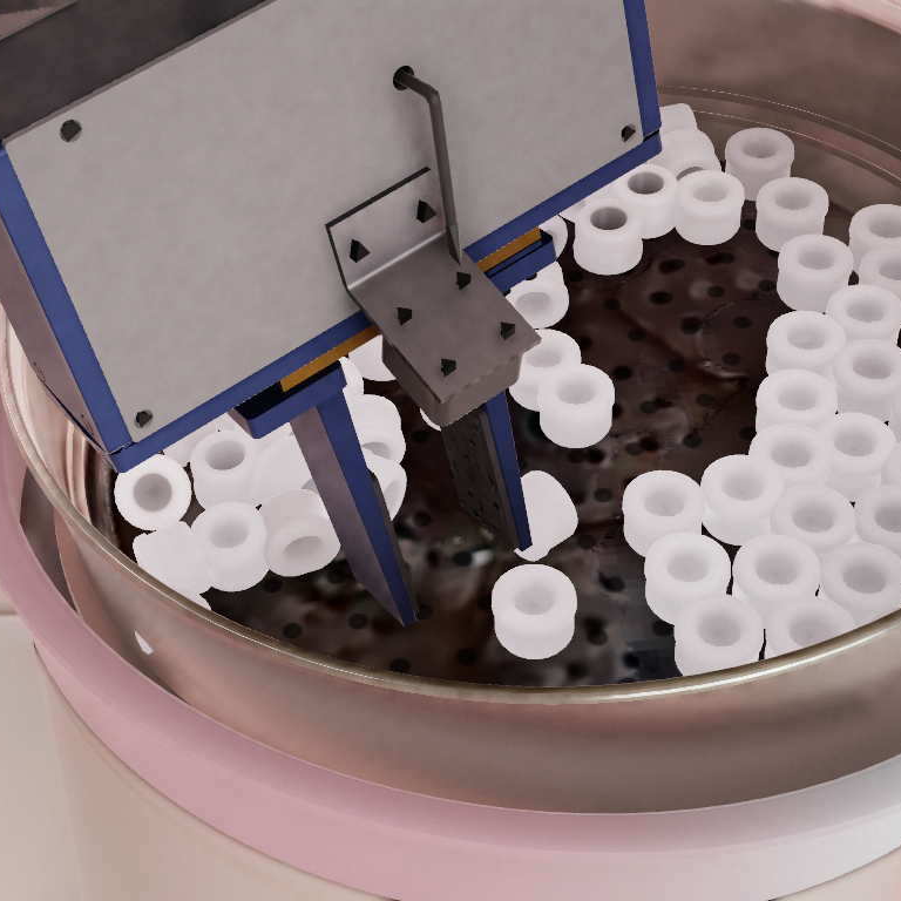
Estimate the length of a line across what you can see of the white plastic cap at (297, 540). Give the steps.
Real size: about 2.6 cm
Endpoints: (278, 494), (310, 571)
Size in the image = sqrt((310 - 278)^2 + (571 - 494)^2) = 83 px
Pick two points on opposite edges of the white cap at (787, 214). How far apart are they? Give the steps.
Real size: about 2.3 cm
Endpoints: (756, 214), (825, 214)
Size in the image = 825 - 756 = 69 px
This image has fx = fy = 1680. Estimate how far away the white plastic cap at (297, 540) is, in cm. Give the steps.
Distance = focal length * real size / size in the image = 1680 * 2.6 / 83 = 52.6 cm
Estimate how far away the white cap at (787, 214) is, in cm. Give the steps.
Distance = focal length * real size / size in the image = 1680 * 2.3 / 69 = 56.0 cm
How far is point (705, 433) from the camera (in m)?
0.533
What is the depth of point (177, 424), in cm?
36.8
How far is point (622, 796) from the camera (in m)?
0.414
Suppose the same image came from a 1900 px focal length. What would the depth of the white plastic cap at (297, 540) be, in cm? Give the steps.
Distance = focal length * real size / size in the image = 1900 * 2.6 / 83 = 59.5 cm
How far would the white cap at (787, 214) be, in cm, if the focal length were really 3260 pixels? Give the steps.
Distance = focal length * real size / size in the image = 3260 * 2.3 / 69 = 108.7 cm
